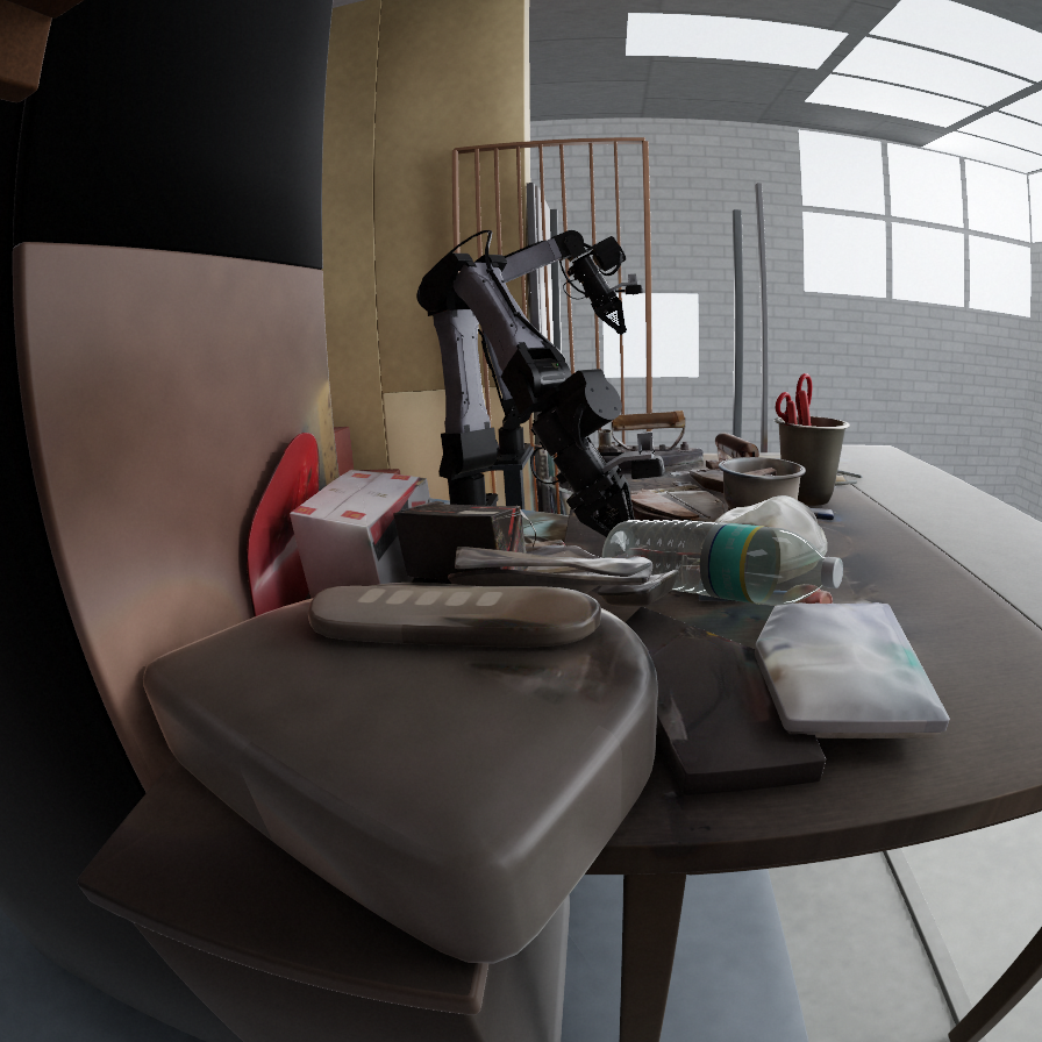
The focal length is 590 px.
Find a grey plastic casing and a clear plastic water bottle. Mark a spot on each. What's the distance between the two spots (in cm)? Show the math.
Grey plastic casing: pixel (302, 730), depth ≈ 30.7 cm
Clear plastic water bottle: pixel (790, 556), depth ≈ 54.3 cm
Gap in the image plane ≈ 37.3 cm
Depth gap = 54.3 − 30.7 = 23.6 cm
Straight-line distance = √(gap in the image plane² + depth gap²) = √(37.3² + 23.6²) = 44.1 cm
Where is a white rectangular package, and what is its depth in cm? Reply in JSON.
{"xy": [813, 679], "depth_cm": 43.5}
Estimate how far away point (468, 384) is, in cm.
90.0
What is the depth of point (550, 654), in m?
0.40
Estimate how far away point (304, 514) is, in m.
0.56
